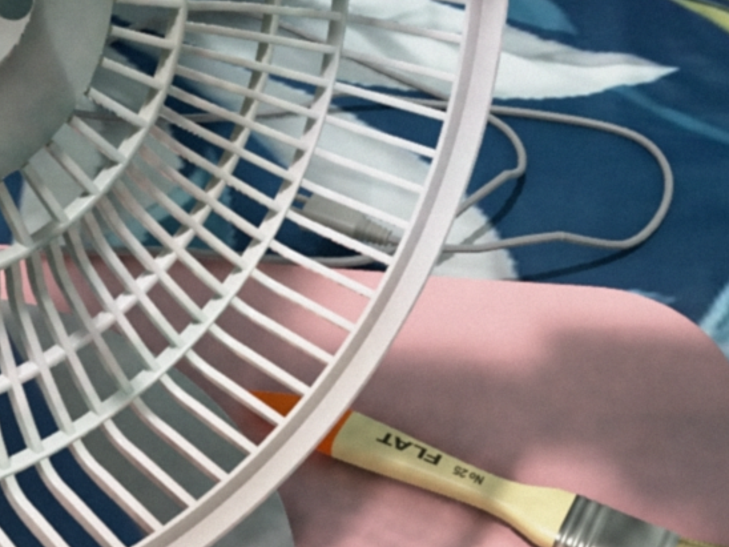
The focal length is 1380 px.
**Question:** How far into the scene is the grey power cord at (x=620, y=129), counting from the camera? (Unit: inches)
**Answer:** 28.2

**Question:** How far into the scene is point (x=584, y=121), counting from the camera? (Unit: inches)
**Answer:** 28.3

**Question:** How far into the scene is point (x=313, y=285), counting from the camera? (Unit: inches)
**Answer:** 23.5

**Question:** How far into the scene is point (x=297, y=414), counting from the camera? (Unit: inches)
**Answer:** 14.4

